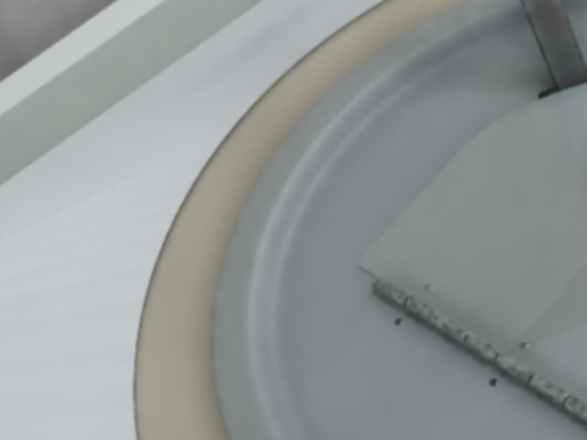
camera to the steel ladle handle at column 546, row 12 distance pls
I need it in cm.
49.5 centimetres.

I need to know if the spot at pixel column 2, row 160 is closer than 40 centimetres to the camera.
No.

How much more distant from the viewpoint is the spot at pixel column 157, row 222 than the spot at pixel column 410, row 417? I need it in cm.
8.4 centimetres.

depth from camera for the spot at pixel column 371, row 176
I need it in cm.
50.8 centimetres.

Given 90 centimetres, is the spot at pixel column 491, row 393 nearer the camera than that?
Yes.

